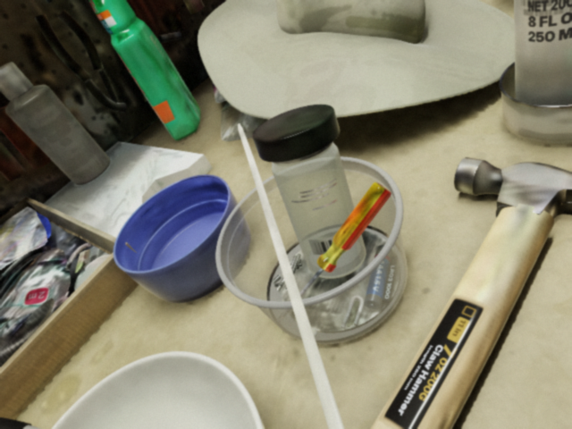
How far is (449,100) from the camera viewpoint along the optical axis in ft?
1.22

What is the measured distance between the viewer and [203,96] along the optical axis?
63.4cm

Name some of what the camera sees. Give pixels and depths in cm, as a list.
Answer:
- green spray bottle (126, 37): 46.4 cm
- white stick (326, 404): 15.5 cm
- hammer (434, 396): 17.9 cm
- blue bowl (189, 212): 37.8 cm
- grey bottle (54, 124): 46.1 cm

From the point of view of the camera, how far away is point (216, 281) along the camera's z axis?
0.31 m

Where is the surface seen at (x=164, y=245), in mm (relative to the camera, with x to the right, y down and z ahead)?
(-115, 29, 375)

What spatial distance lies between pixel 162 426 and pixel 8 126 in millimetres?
430

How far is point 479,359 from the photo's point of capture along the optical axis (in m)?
0.19

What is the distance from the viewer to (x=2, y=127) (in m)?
0.48

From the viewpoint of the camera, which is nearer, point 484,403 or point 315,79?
point 484,403

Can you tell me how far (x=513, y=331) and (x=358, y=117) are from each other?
263 mm

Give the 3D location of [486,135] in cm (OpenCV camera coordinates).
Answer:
(16.1, -6.4, 31.8)

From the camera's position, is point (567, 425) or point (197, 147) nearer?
point (567, 425)

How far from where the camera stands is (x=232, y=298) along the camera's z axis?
0.30 m

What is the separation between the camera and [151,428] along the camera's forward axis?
0.23m

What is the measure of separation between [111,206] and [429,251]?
0.34m

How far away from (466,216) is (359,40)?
8.10 inches

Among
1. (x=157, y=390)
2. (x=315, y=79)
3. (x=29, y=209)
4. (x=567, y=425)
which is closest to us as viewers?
(x=567, y=425)

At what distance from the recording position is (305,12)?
15.65 inches
